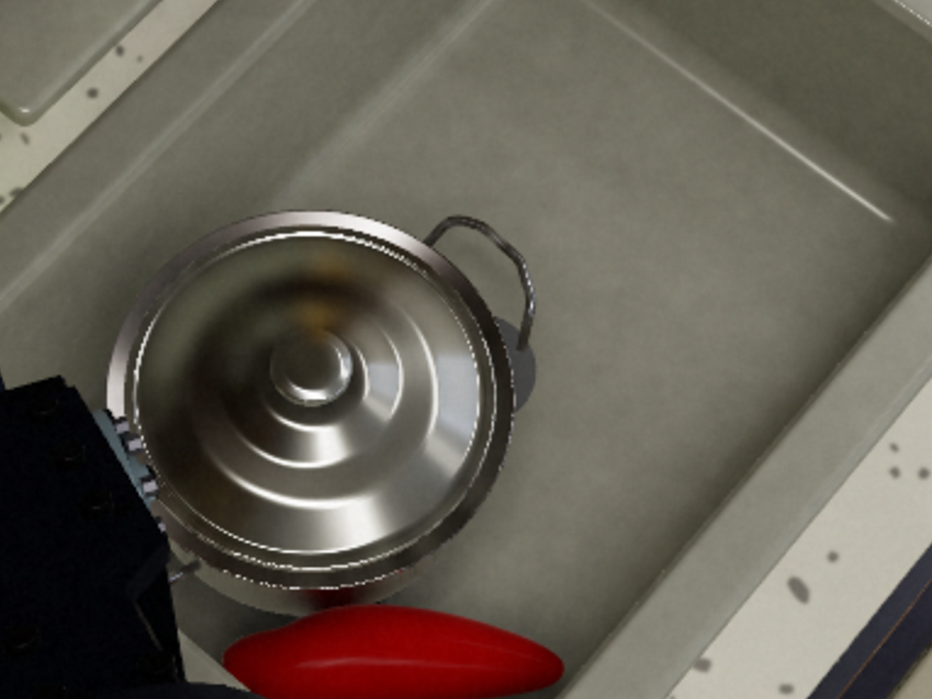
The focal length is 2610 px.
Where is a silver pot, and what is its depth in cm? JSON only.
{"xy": [339, 585], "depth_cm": 60.4}
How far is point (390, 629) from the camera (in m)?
0.62
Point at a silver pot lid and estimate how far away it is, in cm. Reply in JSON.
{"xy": [315, 388], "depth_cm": 60.5}
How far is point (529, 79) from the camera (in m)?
0.72
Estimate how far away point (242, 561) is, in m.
0.61
